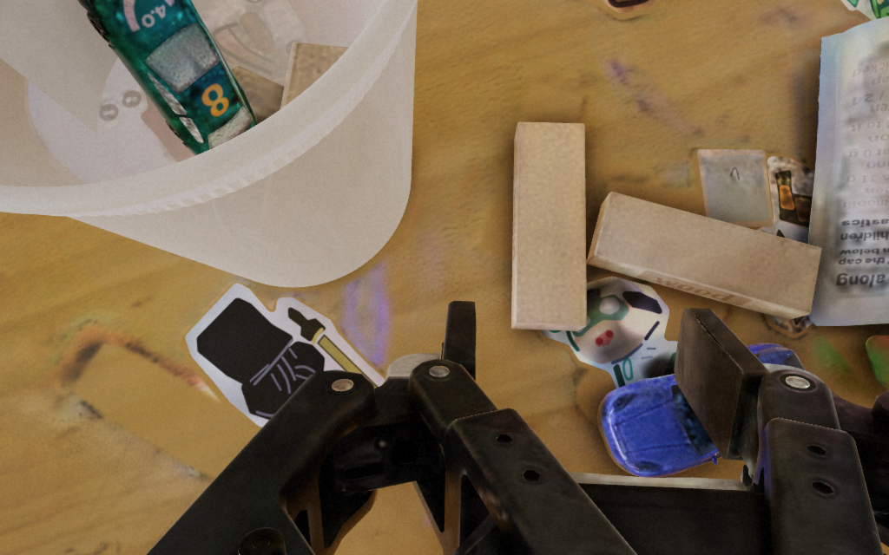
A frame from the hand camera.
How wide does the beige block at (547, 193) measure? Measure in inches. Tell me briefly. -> Best guess: 1.0 inches.
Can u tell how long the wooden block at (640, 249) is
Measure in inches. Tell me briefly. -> Looks like 3.0 inches.
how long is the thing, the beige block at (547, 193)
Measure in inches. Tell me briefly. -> 3.0 inches, roughly.
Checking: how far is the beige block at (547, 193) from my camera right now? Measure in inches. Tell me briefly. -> The beige block at (547, 193) sits about 8.6 inches away.
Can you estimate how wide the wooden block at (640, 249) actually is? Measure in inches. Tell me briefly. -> About 1.1 inches.
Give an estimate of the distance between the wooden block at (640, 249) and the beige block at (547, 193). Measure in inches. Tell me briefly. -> Around 1.5 inches, point to point.
